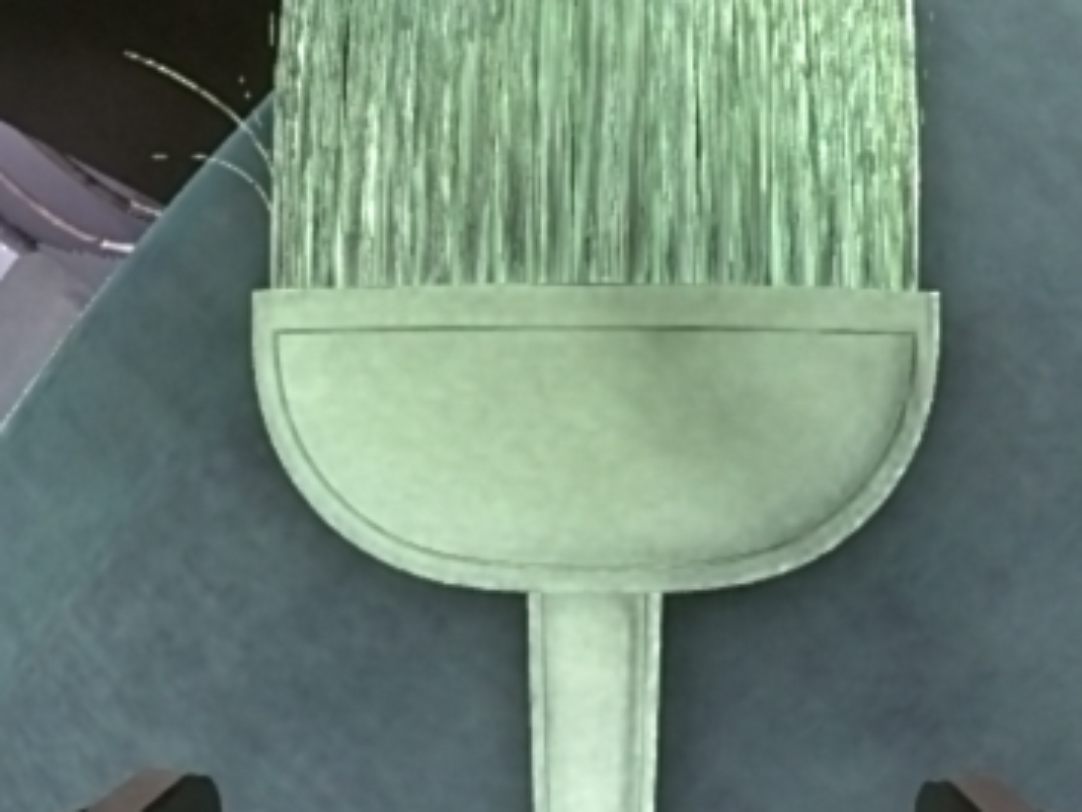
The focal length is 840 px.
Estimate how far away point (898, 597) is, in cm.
14.4
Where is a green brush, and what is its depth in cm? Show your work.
Position in the image: (752, 402)
Edge pixels: (285, 466), (904, 466)
Span in the image = 904 - 285 = 619 px
True span ≈ 10.4 cm
Distance from the camera = focal length × true span / span in the image = 840 × 10.4 / 619 = 14.1 cm
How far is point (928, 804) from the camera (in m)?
0.074
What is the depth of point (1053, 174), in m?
0.143
